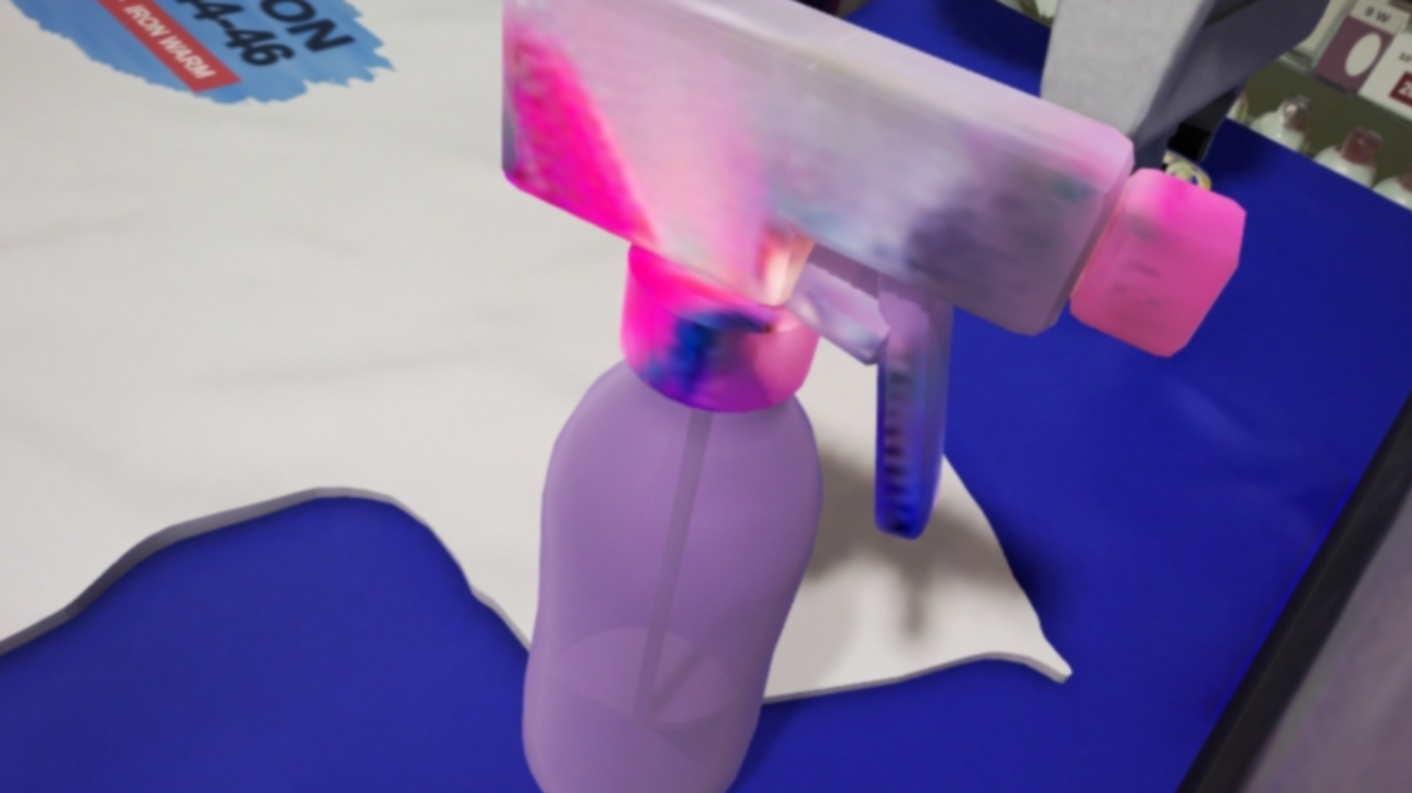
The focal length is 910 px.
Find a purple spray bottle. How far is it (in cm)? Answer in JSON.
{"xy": [658, 514], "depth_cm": 13.9}
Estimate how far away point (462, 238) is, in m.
0.34
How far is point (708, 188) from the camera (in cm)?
11.5
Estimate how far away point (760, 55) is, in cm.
10.2
